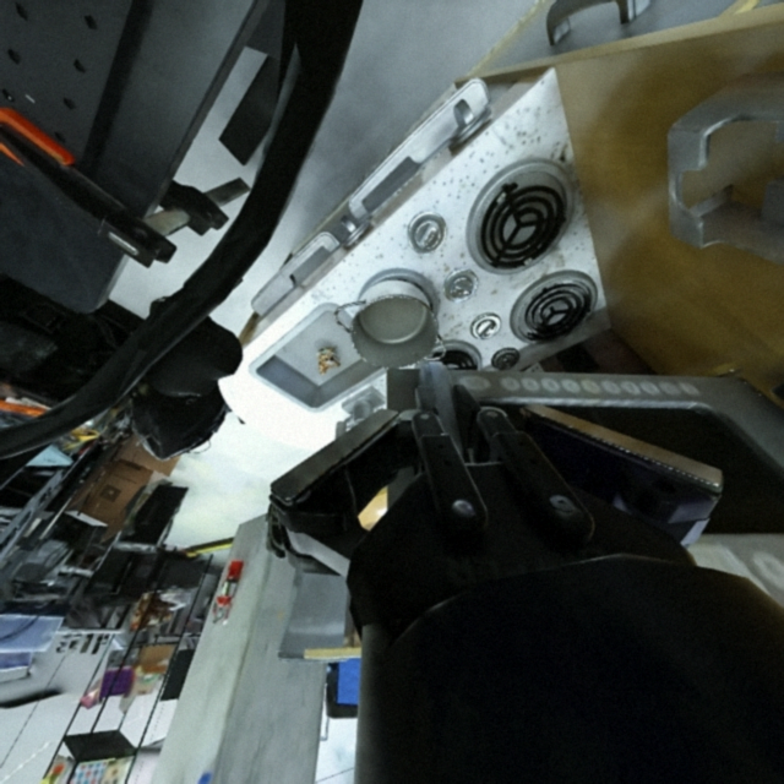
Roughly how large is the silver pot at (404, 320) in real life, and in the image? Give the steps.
Actual span ≈ 13.4 cm
Opposite edges: (368, 289), (415, 363)
Apparent span = sqrt((415 - 368)^2 + (363 - 289)^2) = 88 px
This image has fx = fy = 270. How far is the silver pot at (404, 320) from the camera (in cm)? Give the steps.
Depth = focal length * actual span / apparent span = 270 * 13.4 / 88 = 41.1 cm
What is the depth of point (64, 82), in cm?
17.2
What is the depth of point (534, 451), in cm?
9.0
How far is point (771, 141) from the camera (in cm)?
14.0
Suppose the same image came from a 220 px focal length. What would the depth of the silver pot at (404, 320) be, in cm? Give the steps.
Depth = focal length * actual span / apparent span = 220 * 13.4 / 88 = 33.5 cm
